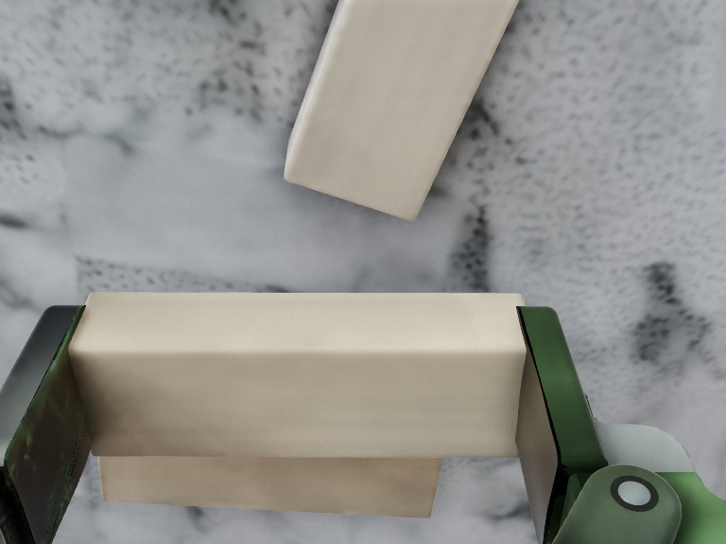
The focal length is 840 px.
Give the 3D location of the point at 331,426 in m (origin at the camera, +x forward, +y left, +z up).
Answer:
(0.142, 0.005, -0.026)

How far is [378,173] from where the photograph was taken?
145 mm

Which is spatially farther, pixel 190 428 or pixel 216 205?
pixel 216 205

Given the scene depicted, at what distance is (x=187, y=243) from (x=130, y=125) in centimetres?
2.7

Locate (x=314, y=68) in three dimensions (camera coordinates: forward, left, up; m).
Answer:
(0.151, 0.009, 0.036)

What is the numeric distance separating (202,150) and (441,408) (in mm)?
66

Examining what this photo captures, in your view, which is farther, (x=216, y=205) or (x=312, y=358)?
(x=216, y=205)

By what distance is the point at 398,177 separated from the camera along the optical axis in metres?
0.14

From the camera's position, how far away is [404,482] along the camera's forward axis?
7.36 inches

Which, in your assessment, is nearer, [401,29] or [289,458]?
[401,29]

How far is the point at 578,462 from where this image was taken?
112mm

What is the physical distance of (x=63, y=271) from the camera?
0.572 ft

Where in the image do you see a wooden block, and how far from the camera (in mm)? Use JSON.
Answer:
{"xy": [354, 383], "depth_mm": 136}

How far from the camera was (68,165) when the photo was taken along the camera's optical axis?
0.16 metres

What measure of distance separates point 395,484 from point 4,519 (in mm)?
93

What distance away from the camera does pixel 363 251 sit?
0.566ft

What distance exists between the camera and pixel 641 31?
14.8 centimetres

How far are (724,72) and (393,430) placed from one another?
8.8 cm
